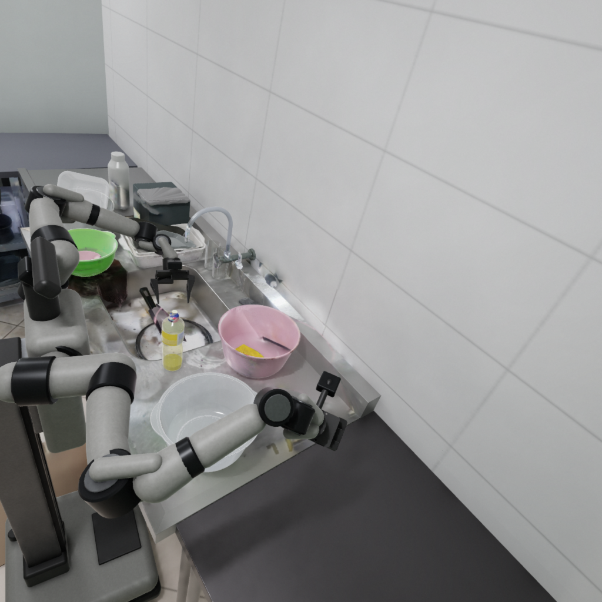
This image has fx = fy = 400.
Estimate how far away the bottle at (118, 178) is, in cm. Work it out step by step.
True size: about 28.2 cm
Edges: (117, 151), (120, 209)
Size in pixels = sqrt((120 - 117)^2 + (209 - 151)^2) = 58 px
Depth = focal length * true size / size in pixels = 400 * 28.2 / 58 = 194.5 cm
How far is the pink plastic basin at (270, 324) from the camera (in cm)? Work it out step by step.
True size: about 26.6 cm
Edges: (221, 341), (299, 341)
Size in pixels = 299 - 221 = 78 px
Depth = focal length * true size / size in pixels = 400 * 26.6 / 78 = 136.4 cm
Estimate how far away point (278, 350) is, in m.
1.50
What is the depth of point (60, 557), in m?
1.41
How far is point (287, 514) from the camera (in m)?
1.03
